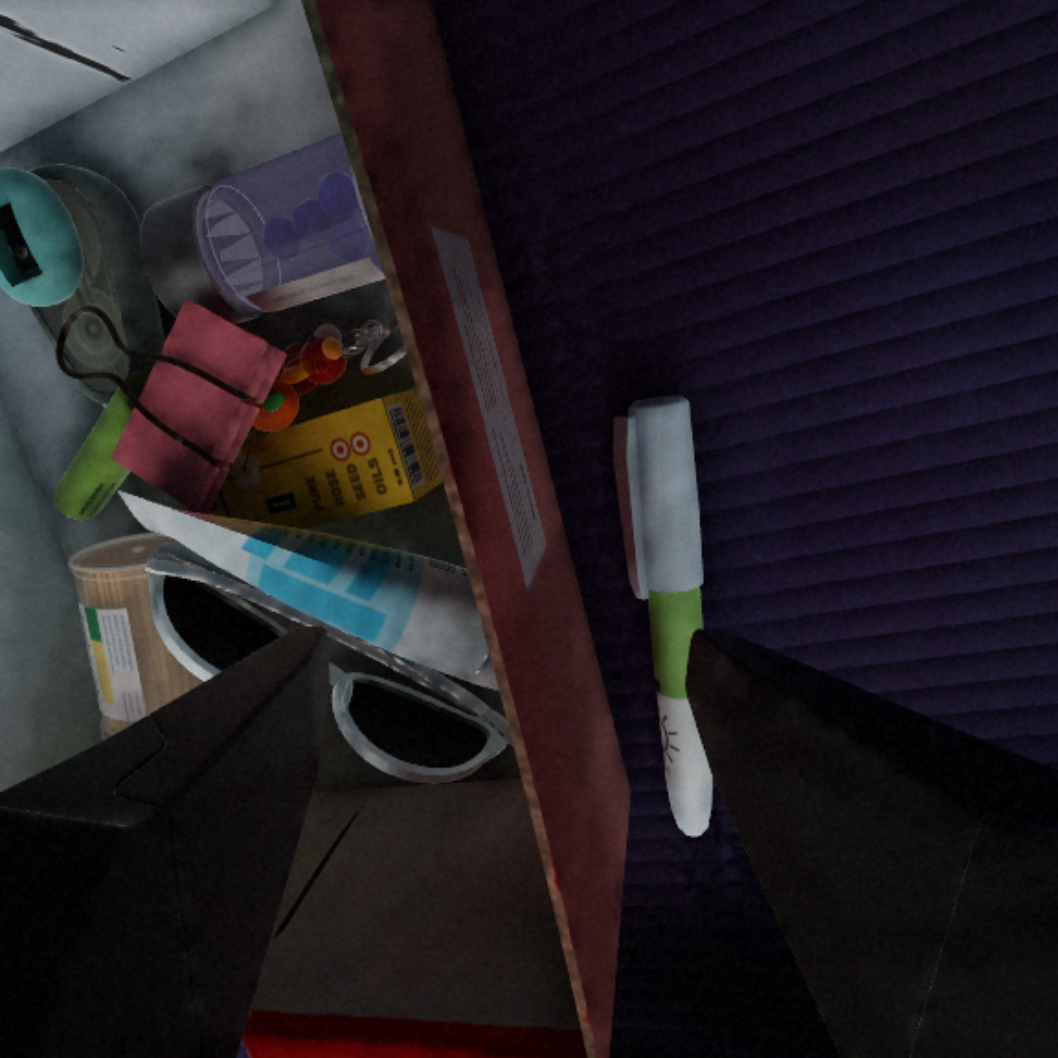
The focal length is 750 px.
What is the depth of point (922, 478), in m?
0.197
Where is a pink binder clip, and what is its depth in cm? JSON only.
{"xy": [180, 454], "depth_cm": 20.7}
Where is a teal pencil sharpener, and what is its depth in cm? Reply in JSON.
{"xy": [48, 245], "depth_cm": 22.2}
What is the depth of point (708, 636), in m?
0.102
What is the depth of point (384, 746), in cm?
23.0
